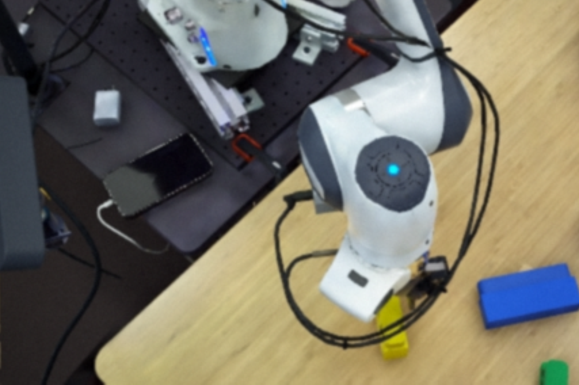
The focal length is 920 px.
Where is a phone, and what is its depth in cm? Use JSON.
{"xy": [159, 185], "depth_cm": 133.2}
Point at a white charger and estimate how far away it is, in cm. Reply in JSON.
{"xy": [106, 99], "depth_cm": 138.6}
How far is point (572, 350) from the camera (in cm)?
119.5
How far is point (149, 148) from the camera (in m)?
1.376
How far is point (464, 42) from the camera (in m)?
1.430
